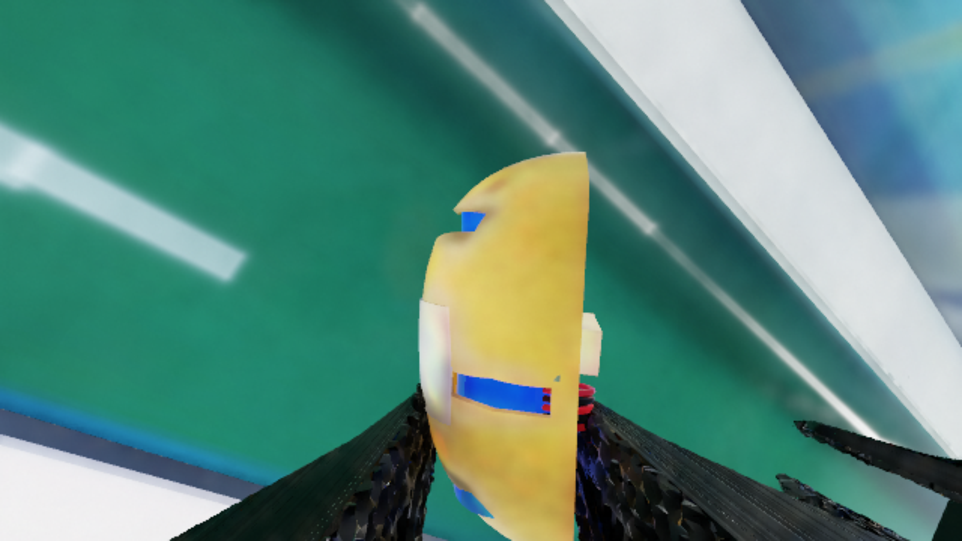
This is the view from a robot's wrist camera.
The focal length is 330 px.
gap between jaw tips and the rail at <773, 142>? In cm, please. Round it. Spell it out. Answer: twenty-seven centimetres
